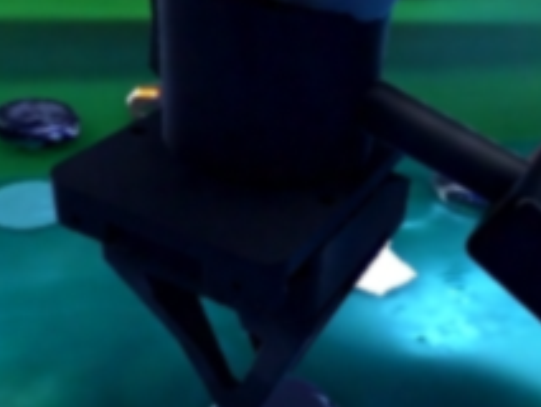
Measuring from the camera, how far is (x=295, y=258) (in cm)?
16.9

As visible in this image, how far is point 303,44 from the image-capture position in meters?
0.168

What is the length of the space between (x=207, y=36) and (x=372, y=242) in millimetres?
78

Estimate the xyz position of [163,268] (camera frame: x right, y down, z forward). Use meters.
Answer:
(-0.028, 0.018, 0.206)

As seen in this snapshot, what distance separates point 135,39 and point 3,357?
1.159 feet

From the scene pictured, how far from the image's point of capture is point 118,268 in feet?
0.718

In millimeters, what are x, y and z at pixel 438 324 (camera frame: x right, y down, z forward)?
(79, 57, 341)

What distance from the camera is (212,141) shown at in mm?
185

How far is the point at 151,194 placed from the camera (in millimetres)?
183

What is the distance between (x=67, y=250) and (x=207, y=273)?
0.220m

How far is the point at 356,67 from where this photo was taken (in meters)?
0.178

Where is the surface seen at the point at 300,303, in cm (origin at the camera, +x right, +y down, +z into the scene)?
(0.8, 2.5, 18.4)

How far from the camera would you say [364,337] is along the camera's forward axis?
1.089 ft

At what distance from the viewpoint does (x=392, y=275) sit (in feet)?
1.189

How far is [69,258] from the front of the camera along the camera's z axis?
14.67 inches
